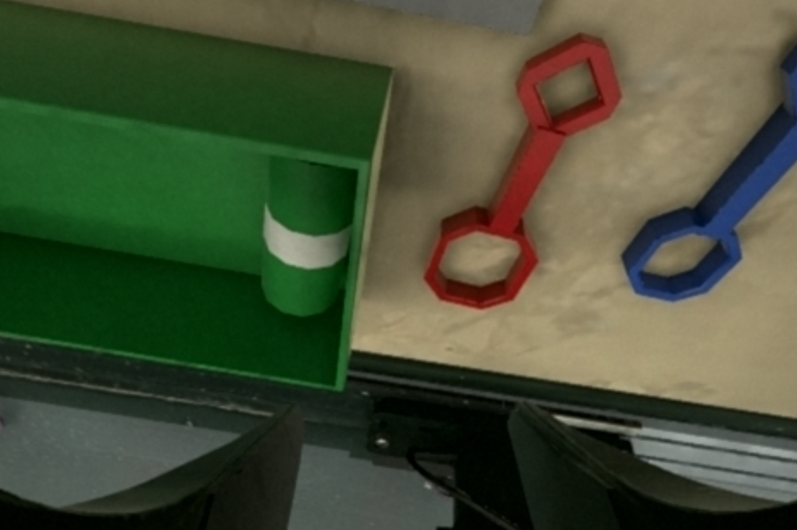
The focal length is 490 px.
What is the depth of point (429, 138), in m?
0.219
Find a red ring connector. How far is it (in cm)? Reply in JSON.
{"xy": [543, 152], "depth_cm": 20.1}
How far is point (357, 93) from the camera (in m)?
0.177
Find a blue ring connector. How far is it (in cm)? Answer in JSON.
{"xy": [756, 157], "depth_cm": 19.7}
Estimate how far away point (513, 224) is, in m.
0.229
